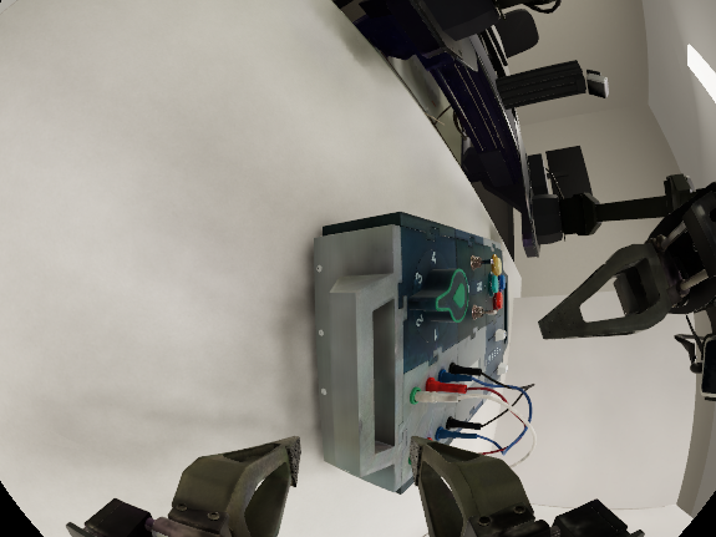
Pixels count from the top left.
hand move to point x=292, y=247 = left: 50 millimetres, up: 111 millimetres, forward: 89 millimetres
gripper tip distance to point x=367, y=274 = 112 millimetres
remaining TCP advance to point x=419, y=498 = 248 millimetres
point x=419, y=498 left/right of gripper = right
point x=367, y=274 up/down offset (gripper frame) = up: 90 millimetres
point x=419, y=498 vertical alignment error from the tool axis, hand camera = down: 277 millimetres
